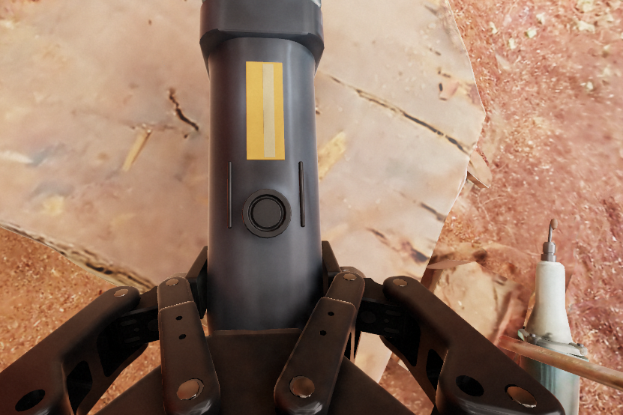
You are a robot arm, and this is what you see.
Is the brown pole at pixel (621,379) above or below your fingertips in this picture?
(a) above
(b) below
b

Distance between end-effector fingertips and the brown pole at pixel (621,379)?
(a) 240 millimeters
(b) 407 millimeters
b

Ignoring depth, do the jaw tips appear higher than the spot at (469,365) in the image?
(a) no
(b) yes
b

